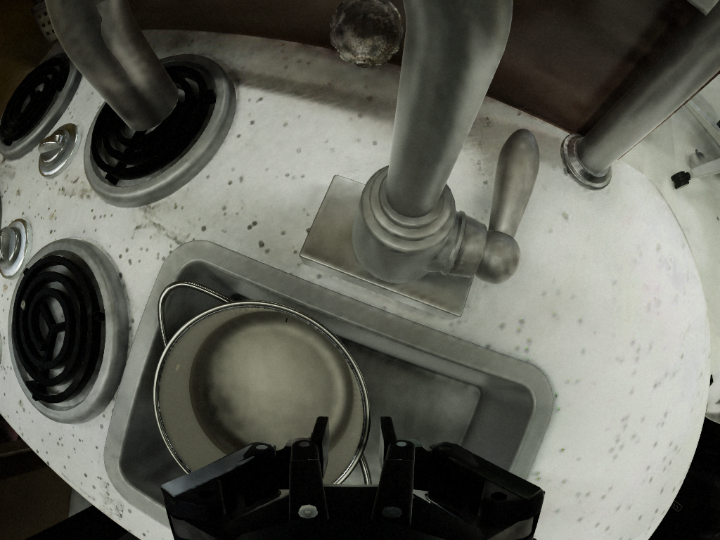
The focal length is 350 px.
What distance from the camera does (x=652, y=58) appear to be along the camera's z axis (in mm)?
122

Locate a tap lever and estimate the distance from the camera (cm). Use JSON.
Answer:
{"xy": [474, 256], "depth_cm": 14.4}

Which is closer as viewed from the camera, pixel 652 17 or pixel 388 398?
pixel 652 17

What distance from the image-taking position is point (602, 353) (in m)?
0.184

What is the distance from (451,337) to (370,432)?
0.107m

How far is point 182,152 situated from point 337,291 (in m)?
0.142

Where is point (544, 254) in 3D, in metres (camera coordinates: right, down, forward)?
(0.114, -0.010, 0.197)

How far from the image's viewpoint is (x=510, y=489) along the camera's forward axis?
98mm

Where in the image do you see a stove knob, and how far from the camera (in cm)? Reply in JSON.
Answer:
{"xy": [60, 143], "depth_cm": 20.6}

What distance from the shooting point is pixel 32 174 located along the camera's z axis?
21.7 centimetres

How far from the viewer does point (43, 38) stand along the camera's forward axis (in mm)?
238

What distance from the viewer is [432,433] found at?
238 mm

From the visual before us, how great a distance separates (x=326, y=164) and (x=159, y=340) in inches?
5.96

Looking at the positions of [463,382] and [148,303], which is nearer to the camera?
[148,303]

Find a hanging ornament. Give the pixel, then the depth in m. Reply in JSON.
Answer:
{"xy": [353, 39], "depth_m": 0.152}

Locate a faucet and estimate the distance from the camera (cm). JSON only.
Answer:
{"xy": [445, 84], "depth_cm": 5.8}

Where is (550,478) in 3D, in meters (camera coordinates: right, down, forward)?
(0.118, 0.129, 0.169)

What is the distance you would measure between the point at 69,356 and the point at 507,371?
0.275 m

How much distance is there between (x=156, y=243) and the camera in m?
0.201

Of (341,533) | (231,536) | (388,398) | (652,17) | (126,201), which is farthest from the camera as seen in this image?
(388,398)

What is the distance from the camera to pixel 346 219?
7.25 inches
